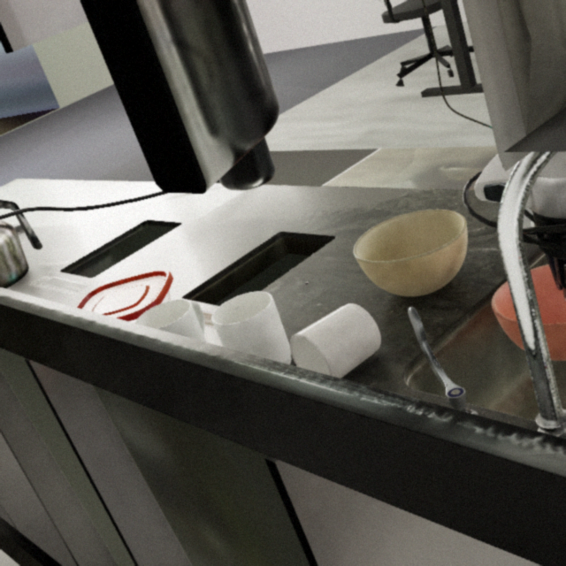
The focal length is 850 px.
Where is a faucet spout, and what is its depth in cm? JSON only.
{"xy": [512, 193], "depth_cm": 60.7}
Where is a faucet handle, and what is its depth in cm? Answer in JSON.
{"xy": [452, 389], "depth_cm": 77.4}
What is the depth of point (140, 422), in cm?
129.5
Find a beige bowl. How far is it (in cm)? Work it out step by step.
Location: (396, 243)
Opposite edges: (360, 265), (467, 243)
Apparent size = √((467 − 360)² + (265 − 243)²) = 109 px
Physical size ≈ 13.7 cm
Depth = focal length × physical size / apparent size = 850 × 13.7 / 109 = 106.8 cm
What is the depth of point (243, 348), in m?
1.006
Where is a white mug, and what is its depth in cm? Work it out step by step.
Location: (337, 338)
Opposite edges: (321, 318), (351, 370)
Apparent size = √((351 − 321)² + (370 − 318)²) = 60 px
Physical size ≈ 6.9 cm
Depth = focal length × physical size / apparent size = 850 × 6.9 / 60 = 97.8 cm
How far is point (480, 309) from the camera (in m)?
1.038
